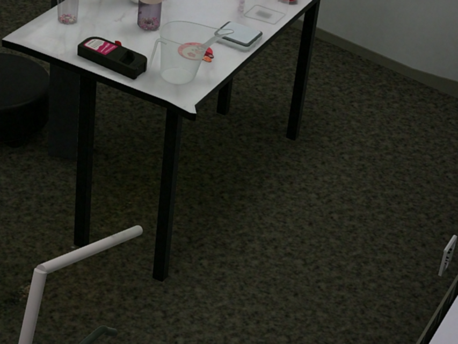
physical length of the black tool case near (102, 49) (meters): 0.24
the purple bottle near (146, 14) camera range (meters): 4.11
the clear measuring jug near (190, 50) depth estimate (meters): 3.80
